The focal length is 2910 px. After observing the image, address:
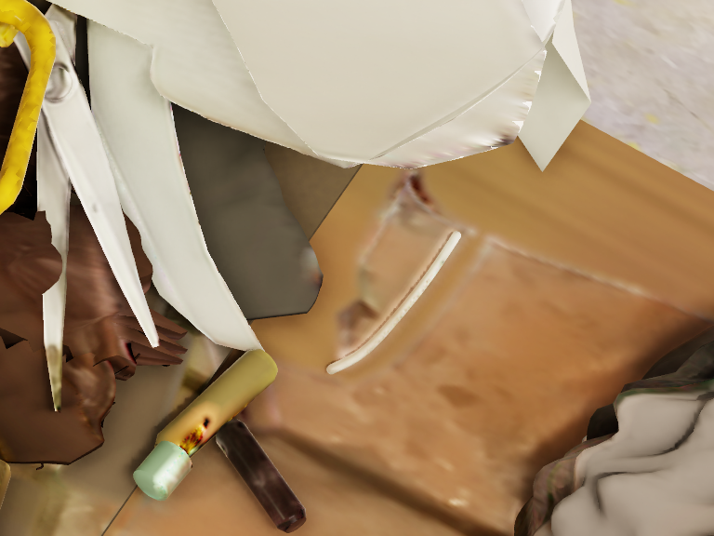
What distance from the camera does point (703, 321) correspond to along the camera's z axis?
3.577 feet

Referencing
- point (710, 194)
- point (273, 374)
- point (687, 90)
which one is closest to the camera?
point (273, 374)

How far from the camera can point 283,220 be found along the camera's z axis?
1073mm

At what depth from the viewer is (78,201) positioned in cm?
108.5

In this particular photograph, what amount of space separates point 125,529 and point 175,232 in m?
0.11

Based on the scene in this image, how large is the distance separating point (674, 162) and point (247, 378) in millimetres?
281

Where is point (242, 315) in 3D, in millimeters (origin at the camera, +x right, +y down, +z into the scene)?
(-42, 17, 1054)

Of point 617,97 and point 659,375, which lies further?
point 617,97

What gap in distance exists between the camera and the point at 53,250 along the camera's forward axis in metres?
1.03

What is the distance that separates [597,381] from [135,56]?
20.7 cm

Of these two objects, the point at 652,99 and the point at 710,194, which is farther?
the point at 652,99

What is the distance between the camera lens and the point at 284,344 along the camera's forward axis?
1068 millimetres

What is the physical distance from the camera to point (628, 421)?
100.7 centimetres

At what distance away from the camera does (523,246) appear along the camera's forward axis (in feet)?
3.60

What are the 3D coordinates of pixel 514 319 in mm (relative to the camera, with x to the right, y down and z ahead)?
(59, 19, 1082)

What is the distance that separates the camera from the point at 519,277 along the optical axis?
1091 mm

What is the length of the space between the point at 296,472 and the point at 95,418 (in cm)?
7.5
